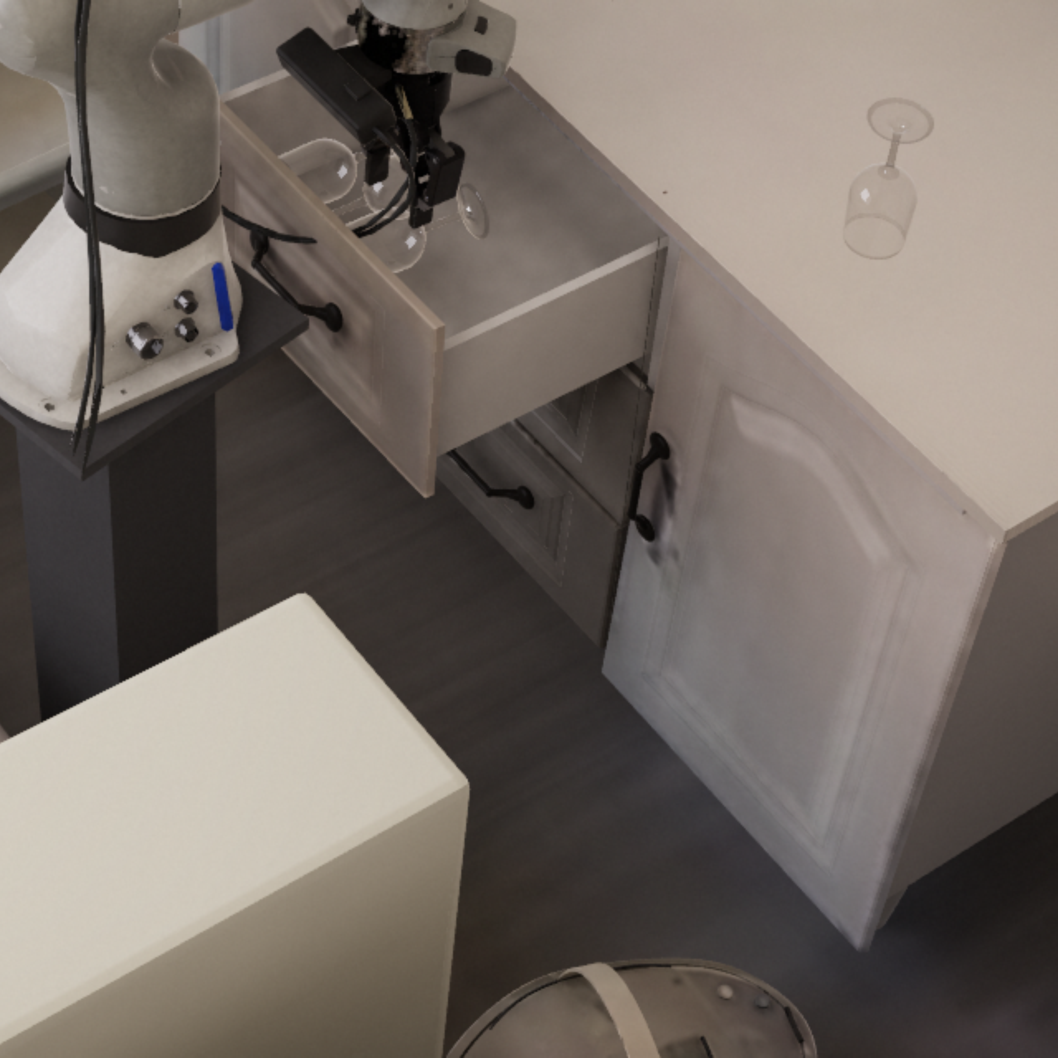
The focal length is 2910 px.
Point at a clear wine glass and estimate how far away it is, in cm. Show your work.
Location: (868, 215)
Edge pixels: (868, 257), (906, 99)
Size in the image = √((906 − 868)² + (257 − 99)²) = 163 px
Real size ≈ 13.8 cm
Depth = focal length × real size ÷ size in the image = 2910 × 13.8 ÷ 163 = 246.4 cm
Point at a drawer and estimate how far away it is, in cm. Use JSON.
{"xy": [483, 475], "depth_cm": 291.1}
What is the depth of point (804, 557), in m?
2.490
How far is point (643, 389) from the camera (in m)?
2.587
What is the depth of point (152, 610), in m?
2.450
